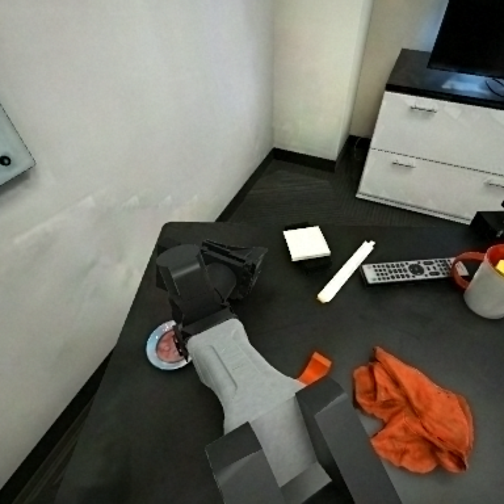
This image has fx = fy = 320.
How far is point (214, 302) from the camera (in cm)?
43.0
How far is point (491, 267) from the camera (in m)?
0.515
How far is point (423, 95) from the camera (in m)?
1.598
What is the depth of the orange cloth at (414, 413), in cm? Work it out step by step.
Actual size ≈ 12.0 cm
Edge pixels: (387, 459), (433, 383)
Apparent size = √((433 − 387)² + (459 − 383)²) = 89 px
Distance = focal length × actual size / apparent size = 320 × 12.0 / 89 = 43.1 cm
